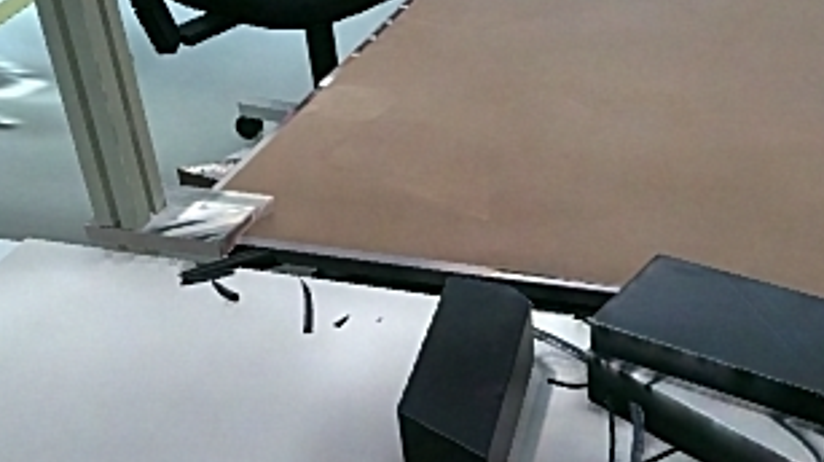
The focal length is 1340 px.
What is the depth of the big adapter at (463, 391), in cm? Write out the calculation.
Actual size ≈ 7.2 cm
Opposite edges: (408, 376), (522, 407)
Size in pixels = √((522 − 408)² + (407 − 376)²) = 118 px
Depth = focal length × actual size ÷ size in pixels = 1340 × 7.2 ÷ 118 = 81.8 cm
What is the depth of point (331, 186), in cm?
105.2
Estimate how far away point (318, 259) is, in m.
0.976
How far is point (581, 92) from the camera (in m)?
1.149
